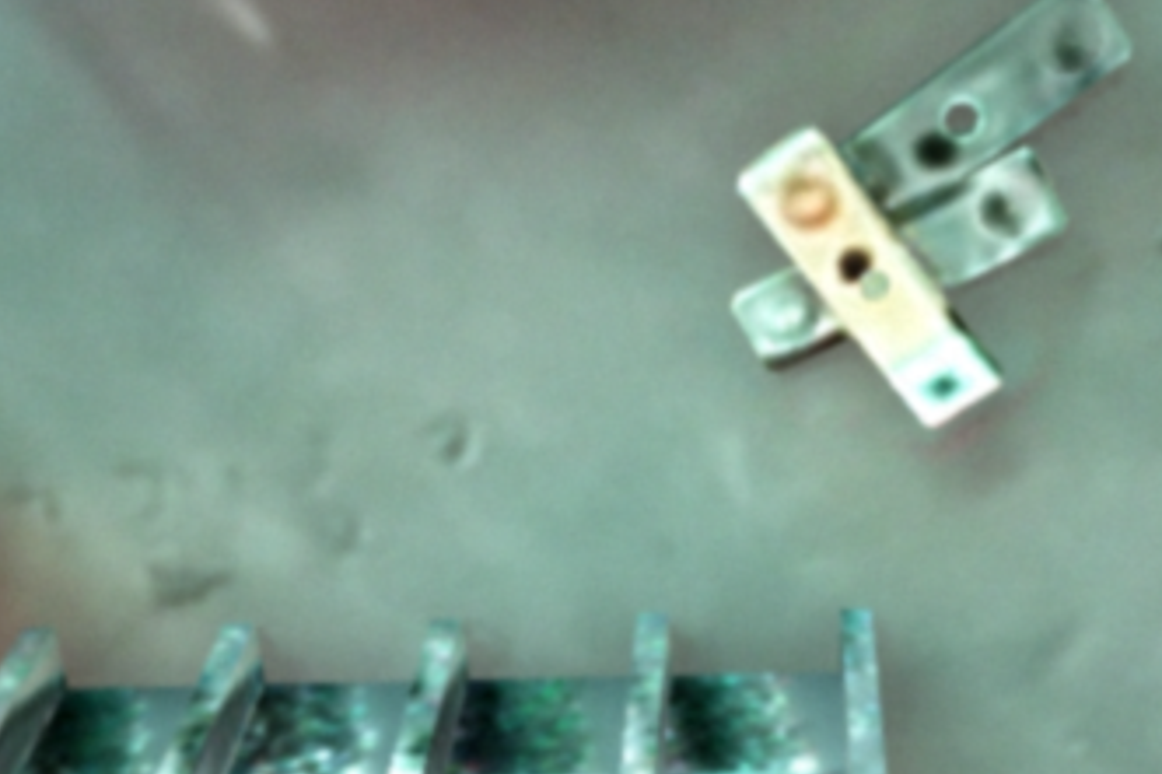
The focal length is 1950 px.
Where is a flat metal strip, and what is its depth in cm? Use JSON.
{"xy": [1020, 187], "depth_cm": 16.7}
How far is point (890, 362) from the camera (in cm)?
17.4
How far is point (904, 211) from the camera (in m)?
0.169
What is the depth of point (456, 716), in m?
0.188
